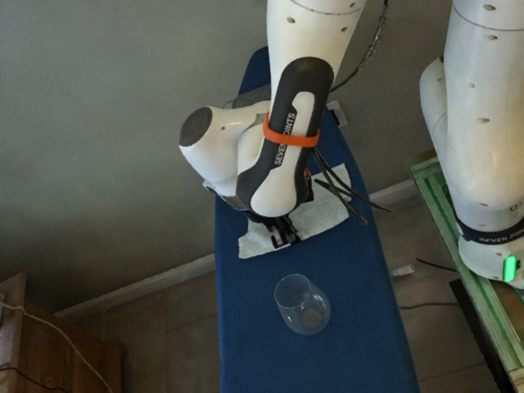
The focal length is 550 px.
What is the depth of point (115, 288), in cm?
238.7
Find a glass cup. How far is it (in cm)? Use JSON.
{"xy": [304, 303], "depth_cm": 93.2}
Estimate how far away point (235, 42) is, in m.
1.512
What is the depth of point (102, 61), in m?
1.504
